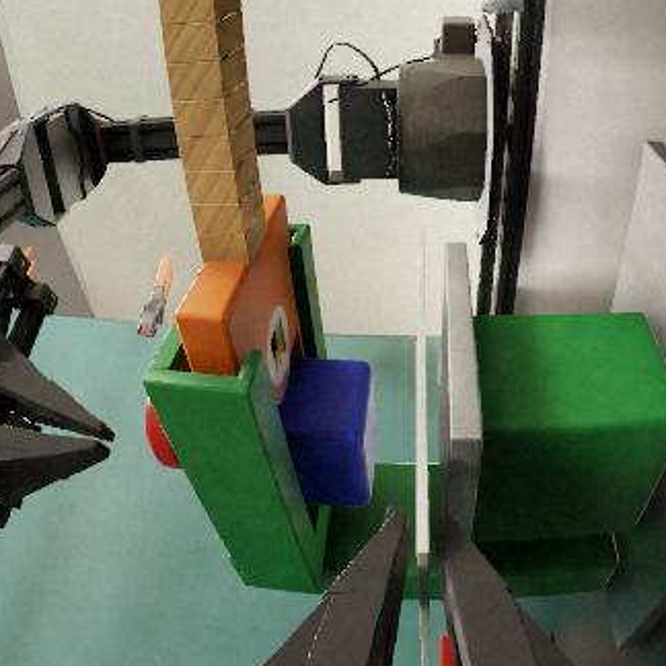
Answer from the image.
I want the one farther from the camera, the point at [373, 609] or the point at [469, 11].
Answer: The point at [469, 11].
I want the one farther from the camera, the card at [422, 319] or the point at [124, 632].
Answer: The point at [124, 632].
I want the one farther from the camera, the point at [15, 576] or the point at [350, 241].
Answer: The point at [350, 241].
